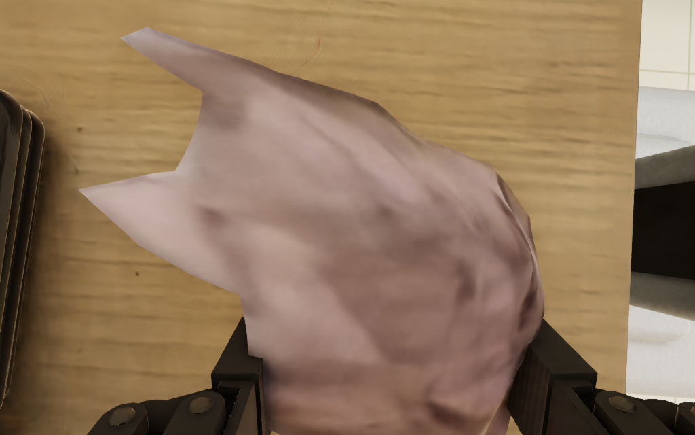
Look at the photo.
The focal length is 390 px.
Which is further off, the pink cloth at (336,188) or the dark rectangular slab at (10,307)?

It's the dark rectangular slab.

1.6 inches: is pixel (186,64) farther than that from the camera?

yes

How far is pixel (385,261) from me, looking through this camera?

About 2.3 inches from the camera.

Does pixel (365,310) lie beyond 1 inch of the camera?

yes

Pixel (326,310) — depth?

2.5 inches, roughly.

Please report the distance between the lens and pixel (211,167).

Roughly 2.5 inches.

